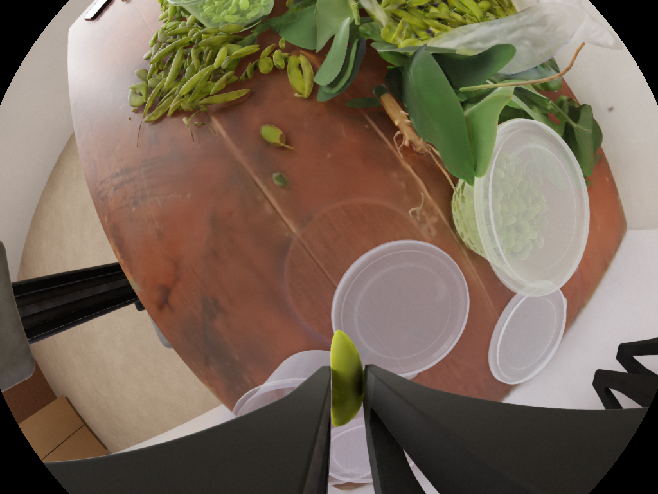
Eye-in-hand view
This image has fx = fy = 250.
Under 1 in from the camera, point 349,408?
A) No
B) Yes
A
From where this photo was taken, how far away is the clear tub located at 473,219?
A) 2.5 in
B) 5.4 in
C) 11.6 in
B
Depth to the small green pod located at 275,133, please.
A) 7.1 in
B) 10.1 in
A
